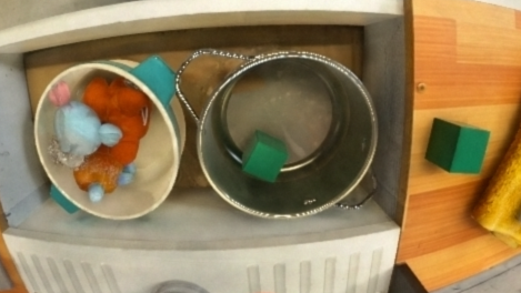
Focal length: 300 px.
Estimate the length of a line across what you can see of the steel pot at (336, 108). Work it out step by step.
Real size ≈ 13.0 cm
Edge pixels: (196, 133), (377, 133)
Size in pixels = 377 − 196 = 181 px
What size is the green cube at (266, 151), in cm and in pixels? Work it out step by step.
Real size ≈ 3.7 cm
Edge pixels: (255, 175), (274, 137)
Size in pixels = √((274 − 255)² + (175 − 137)²) = 42 px
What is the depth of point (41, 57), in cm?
21.1
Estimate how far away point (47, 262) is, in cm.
16.6
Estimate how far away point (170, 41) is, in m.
0.23
